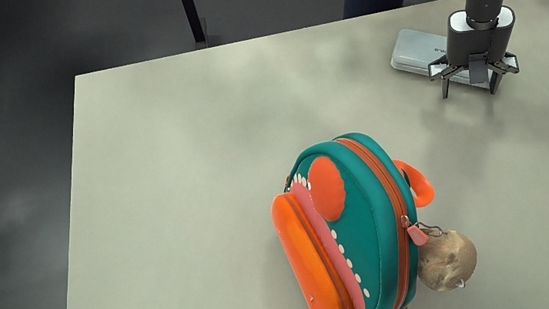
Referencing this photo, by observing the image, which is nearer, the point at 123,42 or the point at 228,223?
the point at 228,223

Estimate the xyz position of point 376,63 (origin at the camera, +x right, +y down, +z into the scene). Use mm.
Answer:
(200, -177, 842)

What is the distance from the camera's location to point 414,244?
0.438 meters

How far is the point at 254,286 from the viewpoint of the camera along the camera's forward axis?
659mm

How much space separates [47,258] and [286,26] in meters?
1.288

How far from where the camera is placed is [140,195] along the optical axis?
2.459 ft

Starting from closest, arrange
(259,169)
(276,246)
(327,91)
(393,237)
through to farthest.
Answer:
(393,237)
(276,246)
(259,169)
(327,91)

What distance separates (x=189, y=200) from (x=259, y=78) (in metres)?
0.270

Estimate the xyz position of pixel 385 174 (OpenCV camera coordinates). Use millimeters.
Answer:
(115, 21, 449)

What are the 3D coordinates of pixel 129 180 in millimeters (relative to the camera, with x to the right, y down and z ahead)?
(-242, 44, 765)

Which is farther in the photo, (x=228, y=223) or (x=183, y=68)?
(x=183, y=68)

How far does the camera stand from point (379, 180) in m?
0.442

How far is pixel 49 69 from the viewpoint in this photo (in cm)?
194.4

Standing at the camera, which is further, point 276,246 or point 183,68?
point 183,68

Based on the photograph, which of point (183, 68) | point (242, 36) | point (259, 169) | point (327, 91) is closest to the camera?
point (259, 169)

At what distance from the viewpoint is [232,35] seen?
1959 millimetres

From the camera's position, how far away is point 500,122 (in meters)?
0.755

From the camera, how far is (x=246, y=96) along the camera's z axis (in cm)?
82.9

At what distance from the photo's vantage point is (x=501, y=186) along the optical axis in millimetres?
697

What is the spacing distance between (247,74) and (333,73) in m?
0.166

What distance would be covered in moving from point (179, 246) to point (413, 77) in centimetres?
51.7

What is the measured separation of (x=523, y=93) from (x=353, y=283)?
531 millimetres

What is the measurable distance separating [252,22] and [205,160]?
135.7 centimetres
